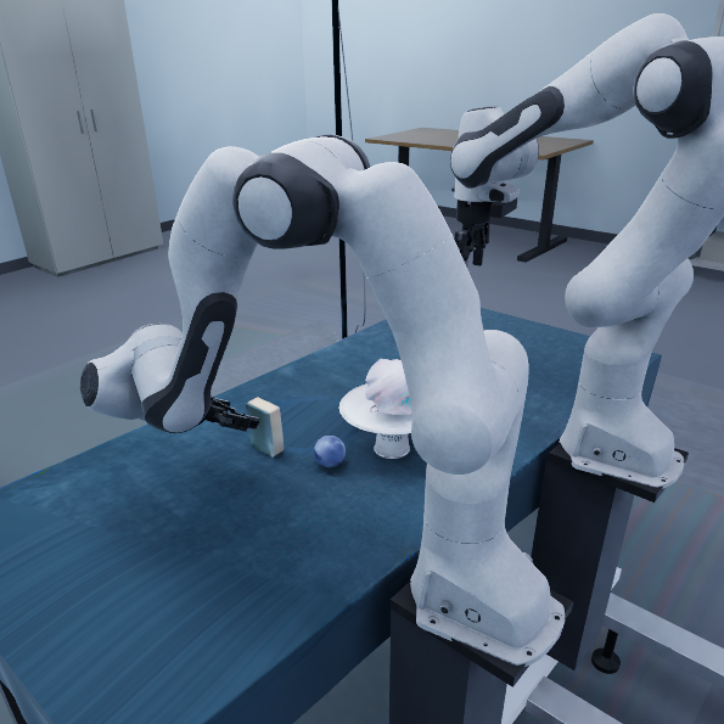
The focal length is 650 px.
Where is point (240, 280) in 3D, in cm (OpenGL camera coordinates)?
(-16.5, 11.0, -88.3)

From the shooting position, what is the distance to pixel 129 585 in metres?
0.99

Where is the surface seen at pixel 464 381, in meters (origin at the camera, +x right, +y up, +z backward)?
(0.112, -0.022, -0.729)

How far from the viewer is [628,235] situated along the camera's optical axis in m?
1.08

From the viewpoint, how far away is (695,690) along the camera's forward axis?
1.65m

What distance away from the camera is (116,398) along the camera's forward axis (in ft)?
3.24

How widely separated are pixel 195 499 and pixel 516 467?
2.021ft

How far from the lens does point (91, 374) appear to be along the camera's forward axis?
38.46 inches

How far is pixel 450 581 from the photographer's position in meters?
0.88

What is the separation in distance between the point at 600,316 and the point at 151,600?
33.14 inches

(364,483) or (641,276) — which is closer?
(641,276)

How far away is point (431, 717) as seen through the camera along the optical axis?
101.1 centimetres

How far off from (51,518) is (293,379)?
2.169 ft

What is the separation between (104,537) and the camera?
1.09 m

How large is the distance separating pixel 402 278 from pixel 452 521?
331mm

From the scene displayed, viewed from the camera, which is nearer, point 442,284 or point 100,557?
point 442,284

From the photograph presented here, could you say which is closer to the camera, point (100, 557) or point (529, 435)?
point (100, 557)

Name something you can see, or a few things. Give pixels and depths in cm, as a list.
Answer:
- sponge (267, 442): 129.7 cm
